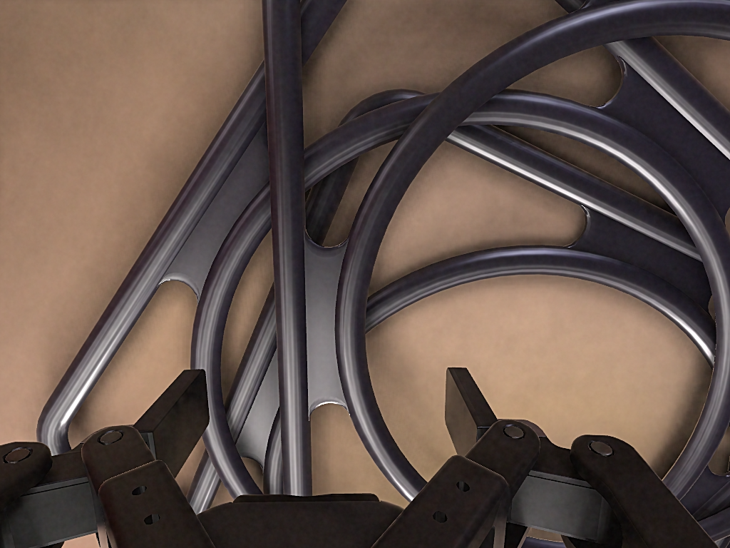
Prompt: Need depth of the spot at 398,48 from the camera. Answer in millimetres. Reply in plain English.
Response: About 176 mm from the camera.

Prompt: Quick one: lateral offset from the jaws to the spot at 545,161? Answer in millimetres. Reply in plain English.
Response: That's 93 mm to the right.

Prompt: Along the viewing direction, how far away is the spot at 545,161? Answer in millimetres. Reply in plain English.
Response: The depth is 181 mm.

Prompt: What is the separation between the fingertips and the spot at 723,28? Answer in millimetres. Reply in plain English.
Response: About 201 mm.

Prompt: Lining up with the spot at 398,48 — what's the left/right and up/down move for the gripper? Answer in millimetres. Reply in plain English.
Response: The offset is 29 mm to the right and 129 mm up.

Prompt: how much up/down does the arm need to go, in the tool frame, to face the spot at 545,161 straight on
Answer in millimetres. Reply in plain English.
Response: Estimate: 82 mm up.

